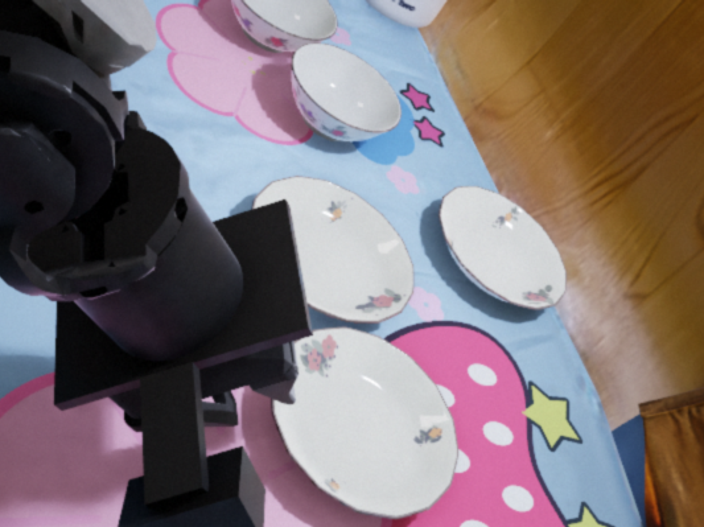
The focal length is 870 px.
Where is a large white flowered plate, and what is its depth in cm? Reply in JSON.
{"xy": [338, 428], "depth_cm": 47.0}
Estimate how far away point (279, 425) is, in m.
0.430
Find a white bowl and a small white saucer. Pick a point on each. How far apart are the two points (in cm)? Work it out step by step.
White bowl: at (333, 110), depth ~ 65.4 cm
Small white saucer: at (478, 223), depth ~ 66.7 cm
Difference in the image plane ~ 14.0 cm
Depth difference = 66.7 - 65.4 = 1.3 cm
Distance = sqrt(difference in the image plane**2 + depth difference**2) = sqrt(14.0**2 + 1.3**2) = 14.1 cm
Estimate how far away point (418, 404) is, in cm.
50.4
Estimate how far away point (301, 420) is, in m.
0.459
